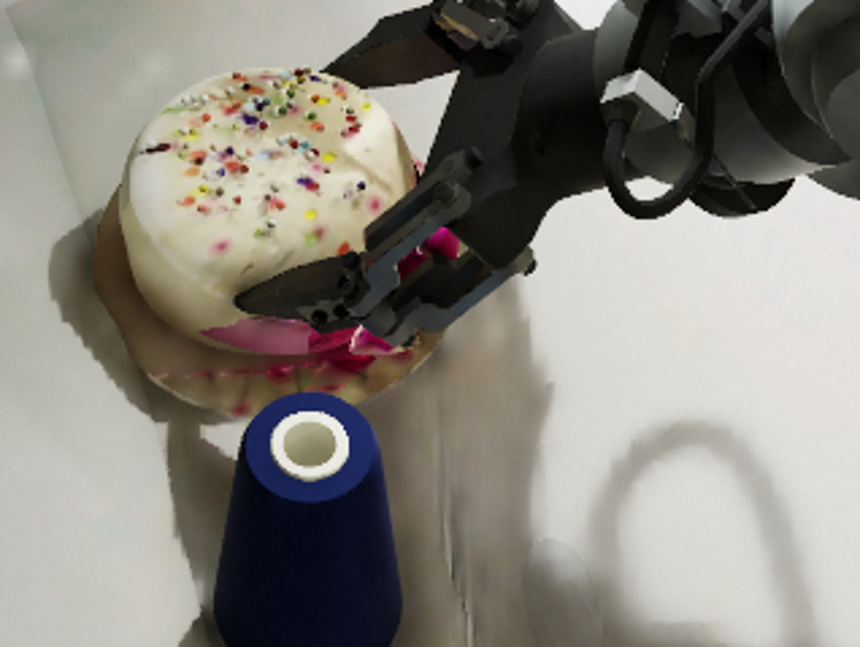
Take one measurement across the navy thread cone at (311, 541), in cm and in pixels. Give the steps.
True size ≈ 5.4 cm
Opposite edges: (222, 541), (394, 541)
Size in the image = 394 − 222 = 172 px
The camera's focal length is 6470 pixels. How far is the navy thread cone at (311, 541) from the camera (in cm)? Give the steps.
Depth = focal length × true size / size in the image = 6470 × 5.4 / 172 = 203.1 cm
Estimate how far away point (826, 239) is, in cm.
216.8
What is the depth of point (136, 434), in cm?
210.8
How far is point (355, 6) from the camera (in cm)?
221.2
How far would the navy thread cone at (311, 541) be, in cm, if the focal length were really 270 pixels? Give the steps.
Depth = focal length × true size / size in the image = 270 × 5.4 / 172 = 8.5 cm
